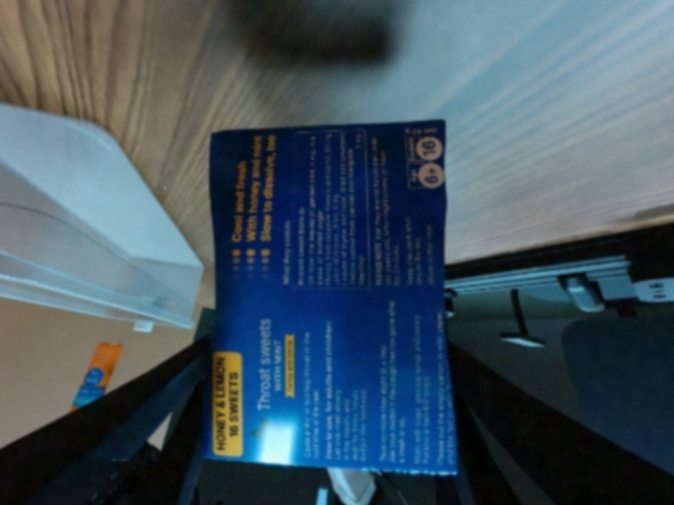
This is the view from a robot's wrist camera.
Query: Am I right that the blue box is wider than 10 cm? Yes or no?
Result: No.
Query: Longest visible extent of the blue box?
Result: 10.9 cm.
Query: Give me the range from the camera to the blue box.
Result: 7.4 cm.
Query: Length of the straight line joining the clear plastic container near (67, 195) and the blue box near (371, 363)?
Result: 16.8 cm.
